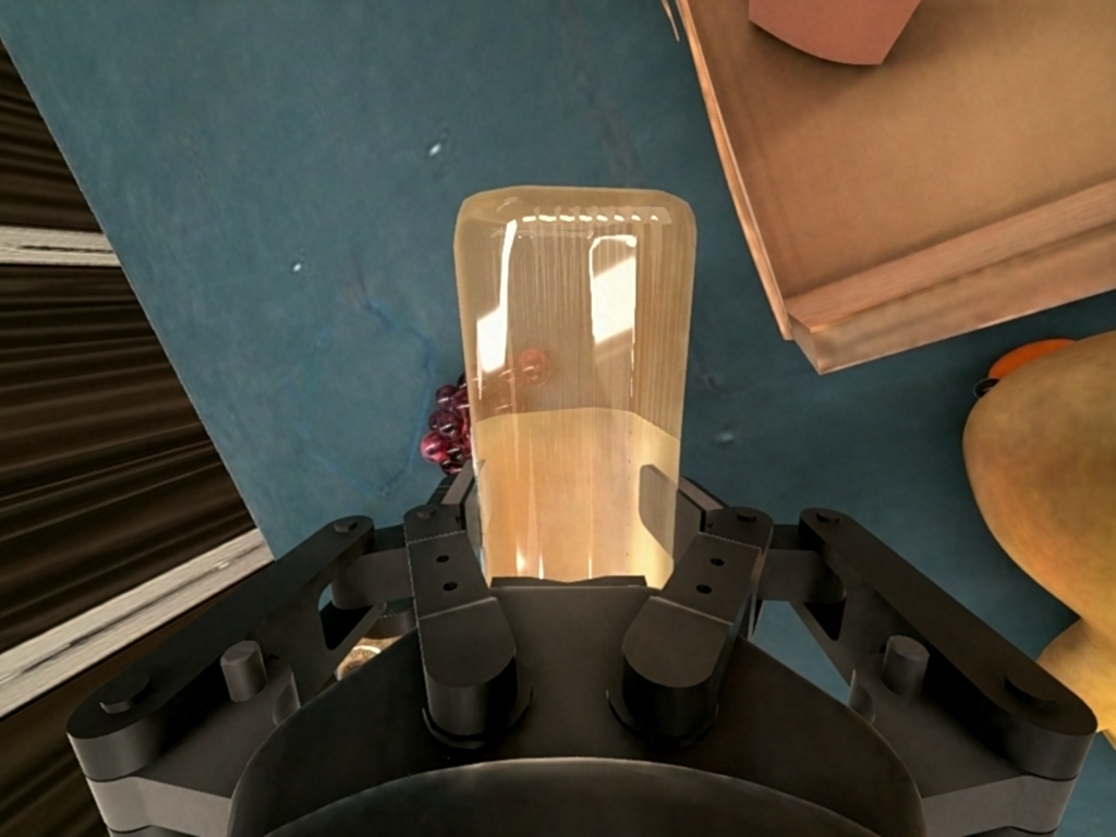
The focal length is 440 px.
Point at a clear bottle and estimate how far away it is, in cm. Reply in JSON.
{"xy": [558, 295], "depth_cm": 9.4}
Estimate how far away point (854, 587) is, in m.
0.086
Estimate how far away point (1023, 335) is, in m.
0.168
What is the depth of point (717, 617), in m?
0.067
